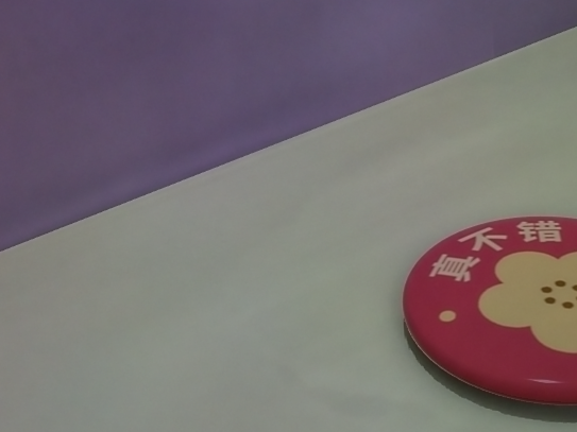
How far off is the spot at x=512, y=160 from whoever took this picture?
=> About 8.5 inches from the camera.
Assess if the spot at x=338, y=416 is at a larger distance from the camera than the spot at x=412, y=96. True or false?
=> False
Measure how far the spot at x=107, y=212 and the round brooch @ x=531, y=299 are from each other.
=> Best guess: 4.1 inches.
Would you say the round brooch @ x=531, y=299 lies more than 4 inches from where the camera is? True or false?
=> True
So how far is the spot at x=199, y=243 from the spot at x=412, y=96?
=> Best guess: 3.3 inches.
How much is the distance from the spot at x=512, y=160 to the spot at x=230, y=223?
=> Looks like 2.7 inches.
